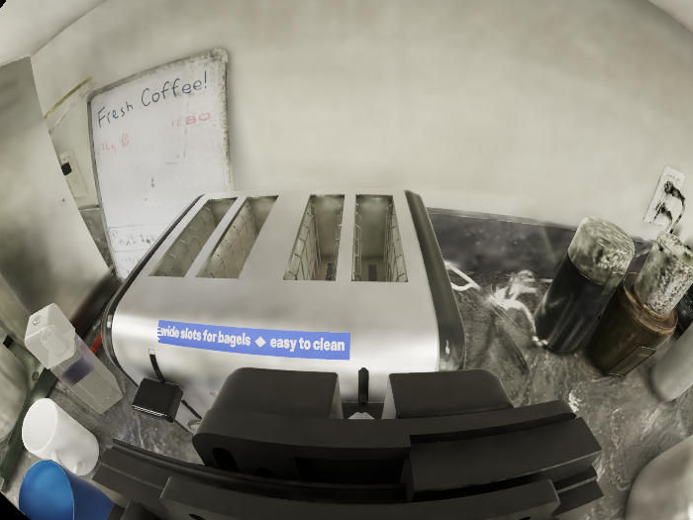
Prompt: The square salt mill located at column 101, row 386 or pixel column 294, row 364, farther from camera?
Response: The square salt mill located at column 101, row 386.

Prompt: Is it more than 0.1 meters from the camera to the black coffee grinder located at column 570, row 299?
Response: Yes.

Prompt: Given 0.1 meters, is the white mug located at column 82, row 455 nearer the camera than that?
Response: No.

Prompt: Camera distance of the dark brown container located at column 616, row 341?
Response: Approximately 0.270 meters.

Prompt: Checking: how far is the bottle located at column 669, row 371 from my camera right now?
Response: Approximately 0.227 meters.

